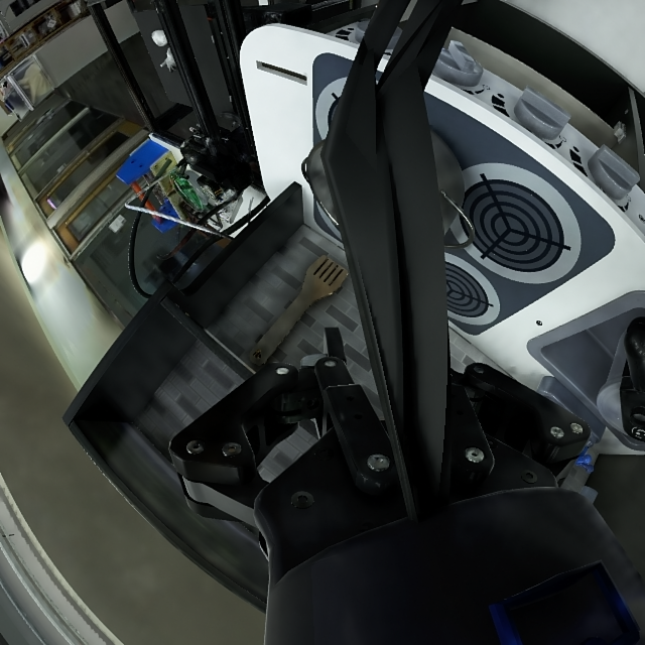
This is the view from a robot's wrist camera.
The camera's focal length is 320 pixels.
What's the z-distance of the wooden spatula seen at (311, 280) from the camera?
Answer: around 40.7 cm
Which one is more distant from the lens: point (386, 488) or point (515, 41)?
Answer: point (515, 41)
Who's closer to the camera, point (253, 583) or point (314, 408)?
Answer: point (314, 408)
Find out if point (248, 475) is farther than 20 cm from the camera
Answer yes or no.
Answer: no
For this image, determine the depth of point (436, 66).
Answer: around 17.6 cm
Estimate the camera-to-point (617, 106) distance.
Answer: around 27.5 cm
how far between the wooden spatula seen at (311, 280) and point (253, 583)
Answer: around 34.6 cm
